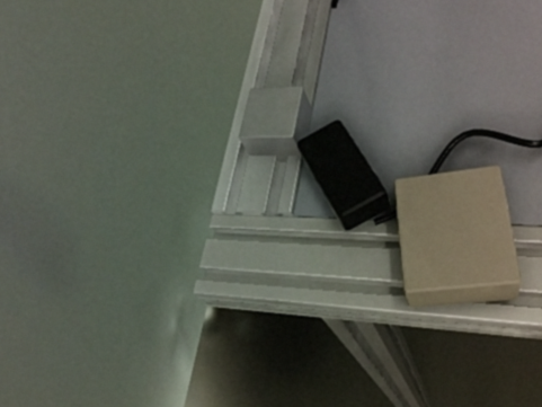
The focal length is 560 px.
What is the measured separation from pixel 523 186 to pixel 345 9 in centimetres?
20.2

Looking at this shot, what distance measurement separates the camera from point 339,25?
441 millimetres

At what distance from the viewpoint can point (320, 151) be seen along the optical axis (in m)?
0.37

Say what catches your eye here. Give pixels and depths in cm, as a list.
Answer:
- small beige box (474,258): 29.8 cm

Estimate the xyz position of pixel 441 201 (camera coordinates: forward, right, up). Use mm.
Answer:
(319, 97, 1)

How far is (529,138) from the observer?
35.1 cm

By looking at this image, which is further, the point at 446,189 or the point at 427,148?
the point at 427,148

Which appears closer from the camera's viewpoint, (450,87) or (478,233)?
(478,233)

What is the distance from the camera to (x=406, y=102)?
391 millimetres

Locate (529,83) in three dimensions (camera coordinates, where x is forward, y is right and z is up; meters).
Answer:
(0.368, 0.168, 0.078)

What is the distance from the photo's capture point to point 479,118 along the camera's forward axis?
0.37 metres

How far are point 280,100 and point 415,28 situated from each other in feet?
0.39

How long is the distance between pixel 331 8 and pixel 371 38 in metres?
0.05

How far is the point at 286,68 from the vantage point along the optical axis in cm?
43.2

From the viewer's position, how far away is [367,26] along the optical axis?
1.418 feet

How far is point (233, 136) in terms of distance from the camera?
417 millimetres

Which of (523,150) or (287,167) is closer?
(523,150)

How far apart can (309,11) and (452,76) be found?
0.449 ft
